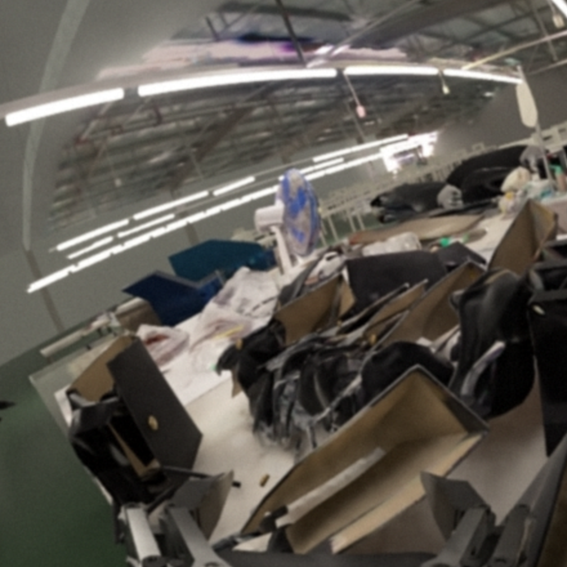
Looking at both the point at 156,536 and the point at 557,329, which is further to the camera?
the point at 557,329

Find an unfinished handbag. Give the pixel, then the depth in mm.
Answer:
(329, 402), 517 mm

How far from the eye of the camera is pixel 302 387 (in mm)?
552

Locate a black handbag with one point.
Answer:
(422, 436)

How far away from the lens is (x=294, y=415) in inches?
24.46

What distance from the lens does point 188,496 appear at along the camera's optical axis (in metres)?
0.137

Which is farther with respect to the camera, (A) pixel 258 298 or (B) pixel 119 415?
(A) pixel 258 298

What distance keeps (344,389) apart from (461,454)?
25.2cm

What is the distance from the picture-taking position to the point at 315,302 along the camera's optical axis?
82.5 centimetres

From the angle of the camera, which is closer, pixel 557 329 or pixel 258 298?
pixel 557 329

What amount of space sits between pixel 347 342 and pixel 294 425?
163 millimetres

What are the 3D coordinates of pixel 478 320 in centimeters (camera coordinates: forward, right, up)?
(41.2, 20.8, -4.0)

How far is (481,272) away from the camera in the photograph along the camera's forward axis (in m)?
0.544

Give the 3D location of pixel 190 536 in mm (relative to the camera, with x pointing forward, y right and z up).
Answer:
(94, -26, -66)

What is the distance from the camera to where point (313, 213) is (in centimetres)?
175.6

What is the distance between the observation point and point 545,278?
0.364m

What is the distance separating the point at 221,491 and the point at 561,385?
336 millimetres

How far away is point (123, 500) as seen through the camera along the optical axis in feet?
1.754
